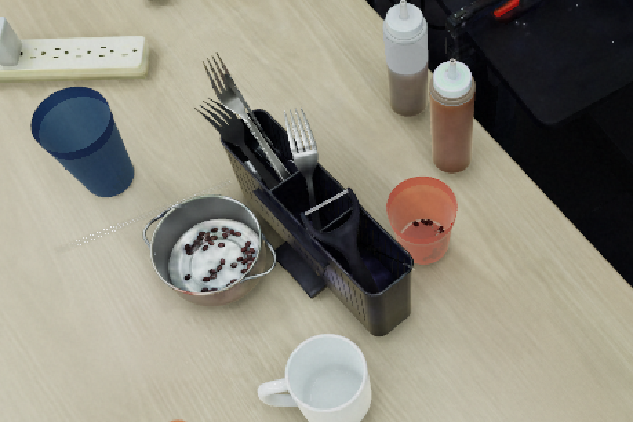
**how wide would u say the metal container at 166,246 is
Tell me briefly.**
Best guess: 121 millimetres.

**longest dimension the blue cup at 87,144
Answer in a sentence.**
I make the blue cup at 87,144 about 131 millimetres.

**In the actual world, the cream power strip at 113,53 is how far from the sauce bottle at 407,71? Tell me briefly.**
Somewhere around 384 millimetres.

